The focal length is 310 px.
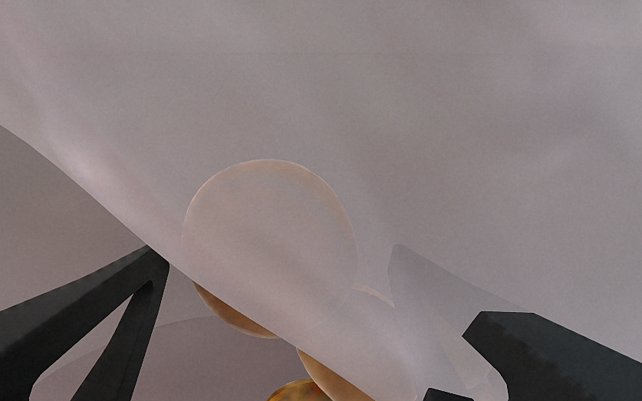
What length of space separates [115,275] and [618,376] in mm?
104

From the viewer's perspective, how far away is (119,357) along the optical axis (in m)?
0.085

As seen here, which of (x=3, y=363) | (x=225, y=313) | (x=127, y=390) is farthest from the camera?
(x=225, y=313)

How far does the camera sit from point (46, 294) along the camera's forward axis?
0.208ft

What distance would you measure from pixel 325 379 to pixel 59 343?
0.364ft

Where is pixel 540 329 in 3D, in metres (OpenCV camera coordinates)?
(0.043, 0.026, 0.065)

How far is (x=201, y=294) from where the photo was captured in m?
0.113

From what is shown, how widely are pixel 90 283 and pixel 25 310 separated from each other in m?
0.014

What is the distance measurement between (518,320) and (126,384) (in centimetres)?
10.3

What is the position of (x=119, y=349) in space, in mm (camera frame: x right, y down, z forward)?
(-61, 45, 87)

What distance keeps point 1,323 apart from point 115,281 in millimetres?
24

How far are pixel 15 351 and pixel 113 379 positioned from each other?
4.3 centimetres

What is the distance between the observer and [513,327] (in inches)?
2.58

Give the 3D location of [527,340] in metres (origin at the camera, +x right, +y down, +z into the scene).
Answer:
(0.038, 0.026, 0.061)

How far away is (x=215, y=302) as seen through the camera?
0.357 ft

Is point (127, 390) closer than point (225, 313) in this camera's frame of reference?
Yes

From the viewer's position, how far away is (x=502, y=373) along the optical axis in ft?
0.213

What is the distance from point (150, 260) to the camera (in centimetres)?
9.6

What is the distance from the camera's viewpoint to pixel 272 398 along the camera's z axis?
167 mm

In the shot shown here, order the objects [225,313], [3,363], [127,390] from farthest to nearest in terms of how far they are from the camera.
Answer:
[225,313], [127,390], [3,363]

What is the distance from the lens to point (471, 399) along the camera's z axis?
0.303 ft

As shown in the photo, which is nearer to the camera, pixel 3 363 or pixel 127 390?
pixel 3 363

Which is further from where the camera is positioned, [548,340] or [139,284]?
[139,284]
